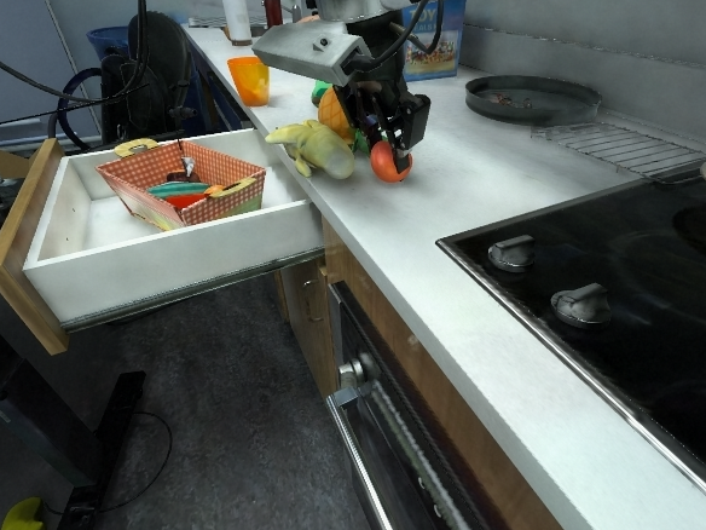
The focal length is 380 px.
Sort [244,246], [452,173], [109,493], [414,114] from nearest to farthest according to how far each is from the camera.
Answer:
1. [414,114]
2. [452,173]
3. [244,246]
4. [109,493]

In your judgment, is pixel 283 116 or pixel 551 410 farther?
pixel 283 116

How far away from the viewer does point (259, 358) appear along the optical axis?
1.383m

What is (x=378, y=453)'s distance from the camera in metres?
0.558

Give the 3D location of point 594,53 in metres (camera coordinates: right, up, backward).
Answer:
(0.478, 0.417, -0.717)

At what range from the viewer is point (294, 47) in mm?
336

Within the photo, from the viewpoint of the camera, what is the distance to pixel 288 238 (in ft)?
2.055

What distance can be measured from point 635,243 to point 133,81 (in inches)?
23.12

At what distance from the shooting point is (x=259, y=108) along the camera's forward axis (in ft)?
2.564

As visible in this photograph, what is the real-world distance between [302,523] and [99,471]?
0.530 meters

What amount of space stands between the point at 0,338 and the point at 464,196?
88.0 centimetres

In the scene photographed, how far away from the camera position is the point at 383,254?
1.250 feet

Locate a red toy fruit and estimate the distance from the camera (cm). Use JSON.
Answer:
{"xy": [381, 156], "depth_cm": 47.2}

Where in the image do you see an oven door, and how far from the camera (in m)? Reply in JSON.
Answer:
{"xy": [391, 518], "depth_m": 0.456}

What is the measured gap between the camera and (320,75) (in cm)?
32.1

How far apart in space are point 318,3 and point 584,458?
0.414 m

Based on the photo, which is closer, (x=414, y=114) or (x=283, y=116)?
(x=414, y=114)

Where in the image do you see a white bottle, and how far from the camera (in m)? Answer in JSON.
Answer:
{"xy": [231, 9], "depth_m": 1.305}

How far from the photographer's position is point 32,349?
1.466 metres

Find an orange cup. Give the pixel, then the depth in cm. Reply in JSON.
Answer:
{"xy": [247, 76], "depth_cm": 73.9}

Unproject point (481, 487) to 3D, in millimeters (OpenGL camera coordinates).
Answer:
(116, -198, -337)

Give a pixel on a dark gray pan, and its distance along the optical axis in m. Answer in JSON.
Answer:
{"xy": [550, 94], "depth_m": 0.801}
